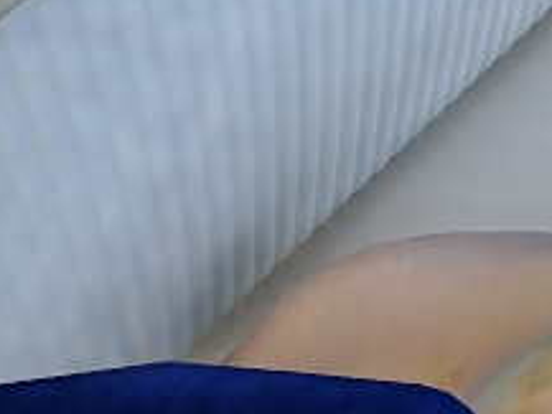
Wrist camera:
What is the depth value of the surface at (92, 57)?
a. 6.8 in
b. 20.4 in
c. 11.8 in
c. 11.8 in
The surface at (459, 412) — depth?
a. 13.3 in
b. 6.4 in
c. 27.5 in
b. 6.4 in
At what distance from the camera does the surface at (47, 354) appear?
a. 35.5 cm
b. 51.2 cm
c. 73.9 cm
a. 35.5 cm
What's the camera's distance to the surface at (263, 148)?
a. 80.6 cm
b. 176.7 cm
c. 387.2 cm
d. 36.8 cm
d. 36.8 cm
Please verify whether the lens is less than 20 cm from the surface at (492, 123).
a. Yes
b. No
b. No
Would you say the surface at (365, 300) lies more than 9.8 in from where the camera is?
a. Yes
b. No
a. Yes
